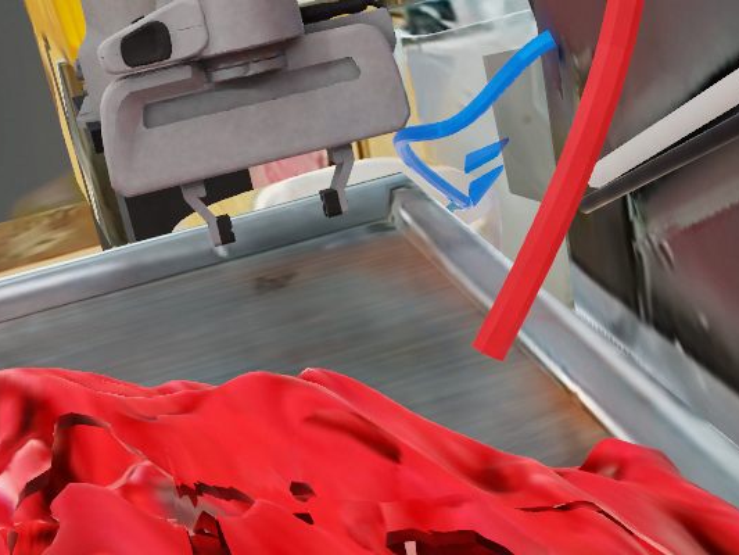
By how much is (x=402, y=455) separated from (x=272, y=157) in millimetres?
427

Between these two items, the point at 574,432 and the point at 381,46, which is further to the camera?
the point at 381,46

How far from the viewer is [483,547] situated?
39.3 cm

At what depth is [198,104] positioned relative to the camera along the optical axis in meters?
0.784

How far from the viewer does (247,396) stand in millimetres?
407

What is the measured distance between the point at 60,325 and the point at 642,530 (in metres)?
0.530

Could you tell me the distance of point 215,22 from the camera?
752 mm

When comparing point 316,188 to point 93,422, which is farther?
point 316,188

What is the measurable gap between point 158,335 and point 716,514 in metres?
0.441

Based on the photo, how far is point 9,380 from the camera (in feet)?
1.377

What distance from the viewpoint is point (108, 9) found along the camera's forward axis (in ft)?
4.252

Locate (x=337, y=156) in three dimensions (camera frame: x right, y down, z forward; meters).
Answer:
(-0.021, -0.080, 0.815)

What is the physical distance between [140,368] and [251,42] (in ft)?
0.712

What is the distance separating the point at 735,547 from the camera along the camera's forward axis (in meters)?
0.473

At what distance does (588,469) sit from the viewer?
546mm

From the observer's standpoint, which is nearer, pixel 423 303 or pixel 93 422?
pixel 93 422

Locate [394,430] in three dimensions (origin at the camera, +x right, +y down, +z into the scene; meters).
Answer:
(0.009, 0.054, 0.433)
